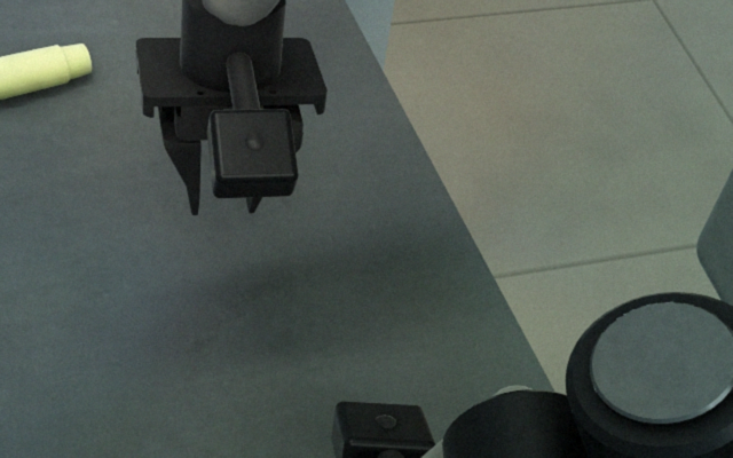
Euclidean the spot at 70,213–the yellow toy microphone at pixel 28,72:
129 mm.
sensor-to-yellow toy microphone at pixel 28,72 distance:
922 mm.
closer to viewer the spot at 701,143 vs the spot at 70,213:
The spot at 70,213.
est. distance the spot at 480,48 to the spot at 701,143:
431 mm.
